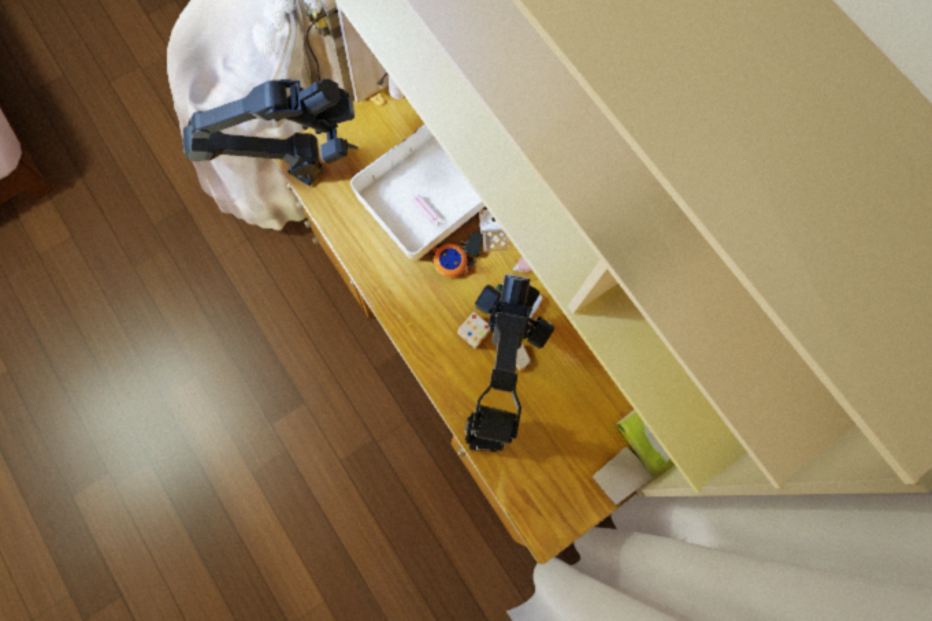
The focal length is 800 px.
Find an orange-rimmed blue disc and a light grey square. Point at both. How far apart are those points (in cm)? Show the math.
Orange-rimmed blue disc: at (452, 255), depth ≈ 196.1 cm
Light grey square: at (623, 479), depth ≈ 182.1 cm
Gap across the image ≈ 63.9 cm
Depth gap = 196.1 - 182.1 = 14.0 cm
Distance = √(gap across the image² + depth gap²) = √(63.9² + 14.0²) = 65.4 cm
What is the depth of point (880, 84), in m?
0.904
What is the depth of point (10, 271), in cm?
272.1
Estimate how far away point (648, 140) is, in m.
0.874
